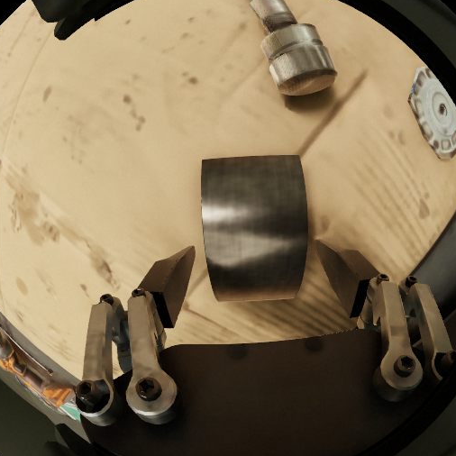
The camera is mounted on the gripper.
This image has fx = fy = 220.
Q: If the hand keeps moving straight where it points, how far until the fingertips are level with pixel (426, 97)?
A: 1.0 cm
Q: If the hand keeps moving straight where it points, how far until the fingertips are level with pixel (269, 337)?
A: 1.6 cm
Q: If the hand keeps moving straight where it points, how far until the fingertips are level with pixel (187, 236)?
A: 1.5 cm
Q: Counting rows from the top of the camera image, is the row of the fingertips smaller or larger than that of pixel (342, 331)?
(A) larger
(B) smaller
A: (B) smaller
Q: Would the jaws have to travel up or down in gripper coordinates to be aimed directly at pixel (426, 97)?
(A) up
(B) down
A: (A) up
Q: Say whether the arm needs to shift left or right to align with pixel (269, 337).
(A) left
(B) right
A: (B) right
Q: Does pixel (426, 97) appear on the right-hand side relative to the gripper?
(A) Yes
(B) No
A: (A) Yes
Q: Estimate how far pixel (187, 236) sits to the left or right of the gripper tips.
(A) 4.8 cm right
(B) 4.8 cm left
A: (B) 4.8 cm left
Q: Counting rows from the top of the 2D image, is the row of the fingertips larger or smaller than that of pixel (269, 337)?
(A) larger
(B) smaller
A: (B) smaller
